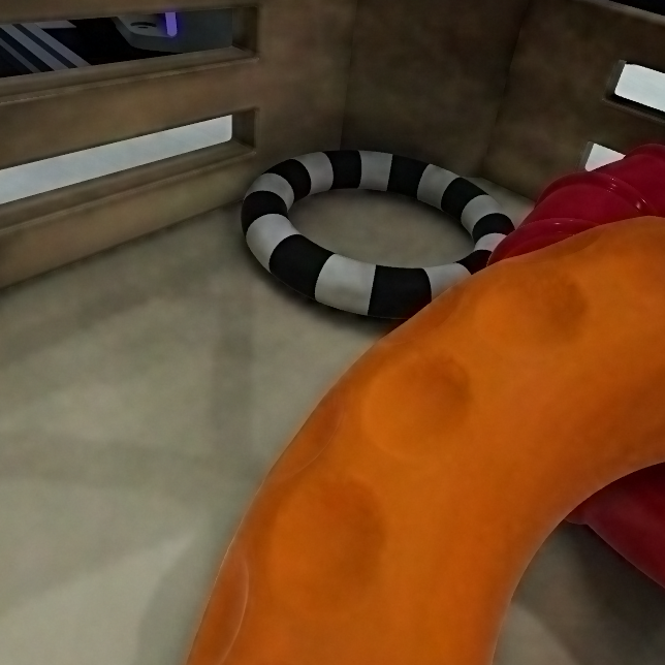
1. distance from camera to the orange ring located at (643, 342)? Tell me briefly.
I'd estimate 4.2 centimeters.
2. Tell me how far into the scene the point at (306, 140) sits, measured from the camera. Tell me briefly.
I'd say 14.0 centimeters.
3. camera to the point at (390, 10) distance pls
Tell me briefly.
That's 12.9 centimeters.
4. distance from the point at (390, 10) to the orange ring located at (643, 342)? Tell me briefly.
That's roughly 11.6 centimeters.
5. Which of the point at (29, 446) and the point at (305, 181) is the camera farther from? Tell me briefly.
Looks like the point at (305, 181).
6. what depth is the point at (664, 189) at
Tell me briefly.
9.2 centimeters or so.
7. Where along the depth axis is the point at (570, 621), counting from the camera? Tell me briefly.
I'd estimate 6.9 centimeters.
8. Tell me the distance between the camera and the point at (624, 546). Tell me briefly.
Close to 6.5 centimeters.
